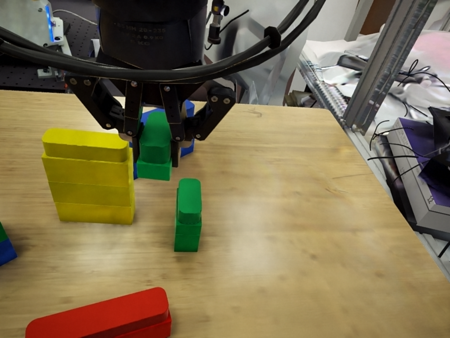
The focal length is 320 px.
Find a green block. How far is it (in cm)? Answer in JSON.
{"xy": [148, 164], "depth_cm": 30.4}
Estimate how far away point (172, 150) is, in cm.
30.8
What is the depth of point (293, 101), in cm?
133.8
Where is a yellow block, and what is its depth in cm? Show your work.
Location: (107, 161)
Edge pixels: (85, 183), (89, 131)
Size in pixels = sqrt((89 - 85)^2 + (183 - 131)^2) = 52 px
Real size ≈ 6.5 cm
Distance from the camera = focal length * real size / size in pixels = 320 * 6.5 / 52 = 40.0 cm
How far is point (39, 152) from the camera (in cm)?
53.0
